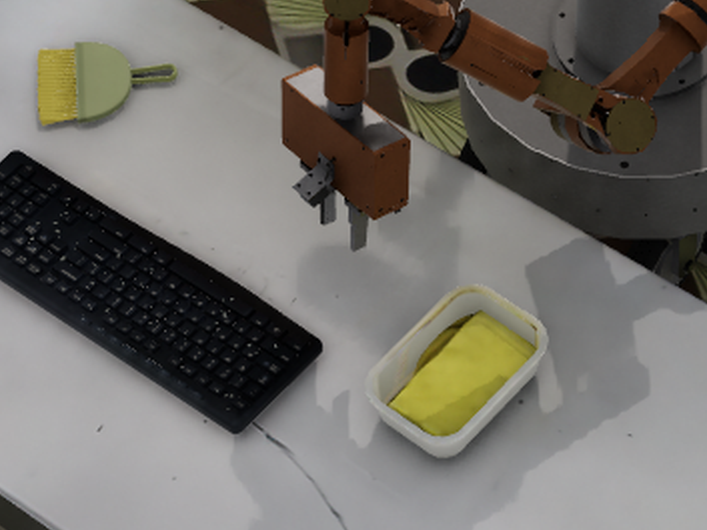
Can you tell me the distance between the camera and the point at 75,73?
284.5cm

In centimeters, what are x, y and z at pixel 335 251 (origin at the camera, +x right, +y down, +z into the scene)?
(-1.9, -1.5, 267.6)

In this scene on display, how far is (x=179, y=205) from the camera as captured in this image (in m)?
2.73

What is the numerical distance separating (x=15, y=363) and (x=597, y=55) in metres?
1.17

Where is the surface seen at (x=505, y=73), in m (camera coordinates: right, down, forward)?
(0.150, -0.189, 2.440)

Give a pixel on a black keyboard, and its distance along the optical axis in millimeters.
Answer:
[173, 347], 2592 millimeters

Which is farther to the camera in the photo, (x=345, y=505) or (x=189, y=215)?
(x=189, y=215)

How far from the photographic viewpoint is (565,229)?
2.67m

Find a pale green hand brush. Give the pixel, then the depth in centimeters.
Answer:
(55,95), 282.6 centimeters

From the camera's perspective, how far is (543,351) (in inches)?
98.96

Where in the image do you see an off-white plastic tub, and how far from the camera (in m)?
(379, 387), 2.529 m

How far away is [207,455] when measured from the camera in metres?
2.54

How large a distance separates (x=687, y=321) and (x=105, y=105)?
0.71 m

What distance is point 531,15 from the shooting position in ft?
11.70

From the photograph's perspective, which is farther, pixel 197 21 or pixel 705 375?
pixel 197 21

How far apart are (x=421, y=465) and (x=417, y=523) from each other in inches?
2.66

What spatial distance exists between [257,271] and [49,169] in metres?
0.28

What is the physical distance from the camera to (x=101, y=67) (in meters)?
2.84

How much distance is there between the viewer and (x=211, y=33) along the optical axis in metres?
2.87

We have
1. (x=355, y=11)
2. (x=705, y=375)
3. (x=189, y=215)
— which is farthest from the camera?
(x=189, y=215)
